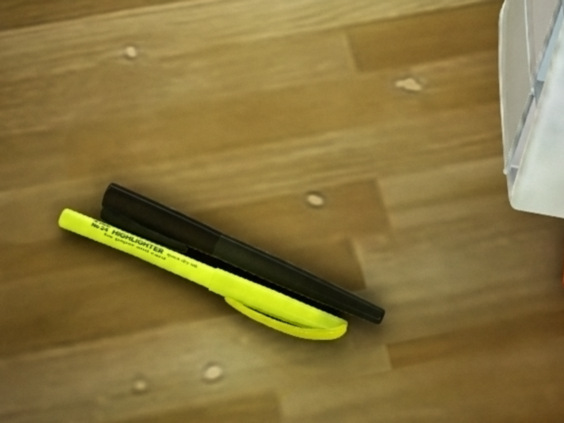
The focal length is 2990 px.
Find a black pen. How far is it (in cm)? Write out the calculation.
Pixel: (184, 228)
Edges: (102, 199), (382, 321)
Size in the image = sqrt((382 - 102)**2 + (321 - 199)**2) = 305 px
True size ~ 13.6 cm
Depth = focal length * true size / size in the image = 2990 * 13.6 / 305 = 133.3 cm
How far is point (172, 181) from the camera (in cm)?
135.2
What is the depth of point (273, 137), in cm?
136.6
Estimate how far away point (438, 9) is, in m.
1.40
